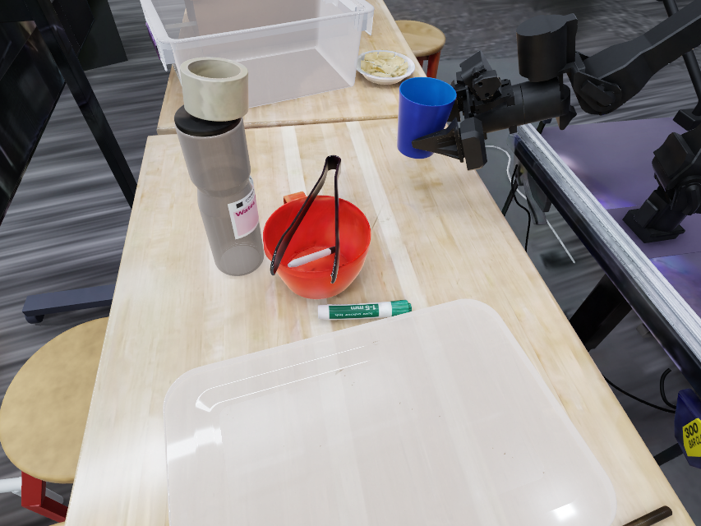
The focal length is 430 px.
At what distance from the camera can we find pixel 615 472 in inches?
17.67

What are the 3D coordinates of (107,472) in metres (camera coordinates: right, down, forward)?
(-0.244, 0.209, 0.421)

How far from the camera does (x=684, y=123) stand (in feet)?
3.23

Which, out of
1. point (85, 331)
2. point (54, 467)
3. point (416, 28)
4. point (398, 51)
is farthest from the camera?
point (416, 28)

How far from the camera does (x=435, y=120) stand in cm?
61.2

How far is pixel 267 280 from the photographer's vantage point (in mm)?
591

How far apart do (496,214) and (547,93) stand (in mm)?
194

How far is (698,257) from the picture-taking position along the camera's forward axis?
0.72 m

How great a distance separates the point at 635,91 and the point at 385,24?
0.83 meters

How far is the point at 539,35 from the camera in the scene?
52.2 cm

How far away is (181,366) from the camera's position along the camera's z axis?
50.0 centimetres

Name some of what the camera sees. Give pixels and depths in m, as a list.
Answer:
- beige tape roll (223,93): 0.404 m
- green marker (359,311): 0.546 m
- blue cup (420,94): 0.659 m
- grey bottle (222,191): 0.475 m

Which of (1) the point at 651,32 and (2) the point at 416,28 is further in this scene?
(2) the point at 416,28

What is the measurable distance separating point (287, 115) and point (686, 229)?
761 mm

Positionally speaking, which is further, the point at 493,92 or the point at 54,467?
the point at 54,467

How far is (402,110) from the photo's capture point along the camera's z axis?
621 millimetres

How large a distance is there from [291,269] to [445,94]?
36.4 cm

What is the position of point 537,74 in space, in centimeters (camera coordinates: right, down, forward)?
(23.9, -24.2, 55.7)
